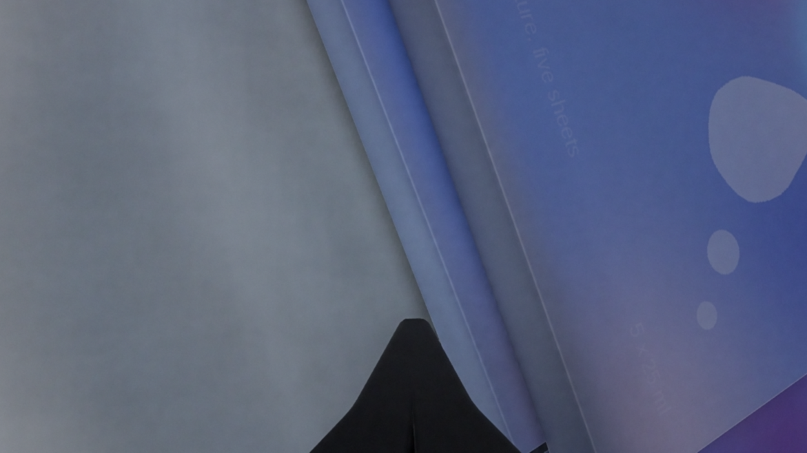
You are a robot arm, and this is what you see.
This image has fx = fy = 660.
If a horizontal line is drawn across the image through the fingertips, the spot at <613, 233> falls above it.
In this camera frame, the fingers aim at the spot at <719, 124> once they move up.
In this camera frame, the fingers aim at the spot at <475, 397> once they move down.
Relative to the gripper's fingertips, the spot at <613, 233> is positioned 4.2 centimetres to the right, 0.7 centimetres up and 2.6 centimetres forward.
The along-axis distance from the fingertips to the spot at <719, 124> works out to 5.2 centimetres.
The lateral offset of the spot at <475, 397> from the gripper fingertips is 1.4 centimetres to the right.
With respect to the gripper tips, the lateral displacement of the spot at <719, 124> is 7.2 centimetres to the right.
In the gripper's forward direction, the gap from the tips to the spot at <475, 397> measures 1.9 centimetres.
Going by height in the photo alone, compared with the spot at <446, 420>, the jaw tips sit higher.
